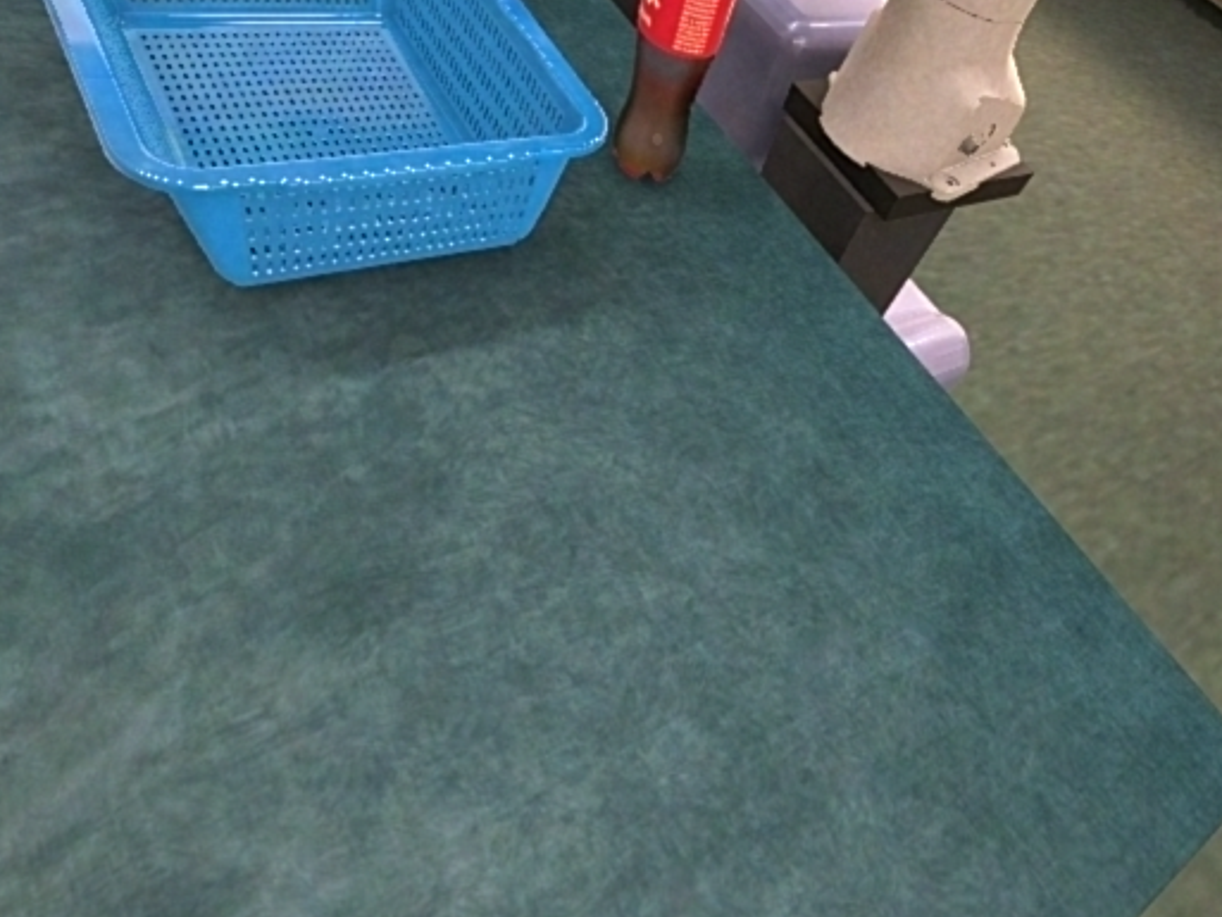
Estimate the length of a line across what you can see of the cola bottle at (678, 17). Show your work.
True size ≈ 6.0 cm
Opposite edges: (640, 8), (724, 29)
Apparent size = √((724 − 640)² + (29 − 8)²) = 87 px
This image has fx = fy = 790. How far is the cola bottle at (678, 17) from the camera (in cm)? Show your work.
Depth = focal length × true size ÷ apparent size = 790 × 6.0 ÷ 87 = 54.5 cm
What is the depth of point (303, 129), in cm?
56.1
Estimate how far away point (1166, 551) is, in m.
1.67
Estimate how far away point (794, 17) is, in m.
0.84
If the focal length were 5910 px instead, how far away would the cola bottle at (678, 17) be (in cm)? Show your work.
Depth = focal length × true size ÷ apparent size = 5910 × 6.0 ÷ 87 = 407.6 cm
